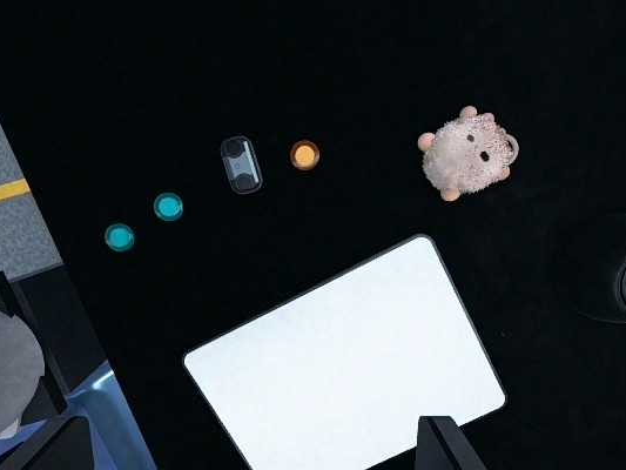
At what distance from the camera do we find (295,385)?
1.121 feet

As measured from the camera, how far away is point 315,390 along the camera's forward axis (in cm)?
34.4

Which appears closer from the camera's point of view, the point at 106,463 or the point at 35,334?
the point at 35,334

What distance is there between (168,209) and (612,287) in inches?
16.50

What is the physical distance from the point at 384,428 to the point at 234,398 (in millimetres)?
175

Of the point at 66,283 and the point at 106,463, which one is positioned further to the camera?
the point at 106,463

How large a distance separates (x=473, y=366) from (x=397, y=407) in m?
0.096

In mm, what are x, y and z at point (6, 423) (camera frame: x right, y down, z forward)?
(-321, 197, 303)

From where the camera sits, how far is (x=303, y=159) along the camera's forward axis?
300 millimetres

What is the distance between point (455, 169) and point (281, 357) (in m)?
0.257

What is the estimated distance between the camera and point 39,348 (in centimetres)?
31.4

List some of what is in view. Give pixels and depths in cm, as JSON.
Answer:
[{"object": "black teapot", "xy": [612, 234], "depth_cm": 30.0}, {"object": "orange token", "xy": [303, 149], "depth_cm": 29.9}, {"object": "white board", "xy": [302, 361], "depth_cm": 33.7}, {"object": "teal token", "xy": [173, 205], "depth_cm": 30.0}, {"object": "plush toy", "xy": [451, 153], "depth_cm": 27.7}]

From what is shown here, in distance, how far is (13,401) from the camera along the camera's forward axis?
29.6 centimetres

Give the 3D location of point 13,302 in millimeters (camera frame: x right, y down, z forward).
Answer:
(-320, 72, 310)

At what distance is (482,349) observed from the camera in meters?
0.347

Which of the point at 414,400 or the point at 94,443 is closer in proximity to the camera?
the point at 414,400

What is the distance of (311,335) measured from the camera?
333 mm

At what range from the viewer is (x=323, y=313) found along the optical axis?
1.080ft
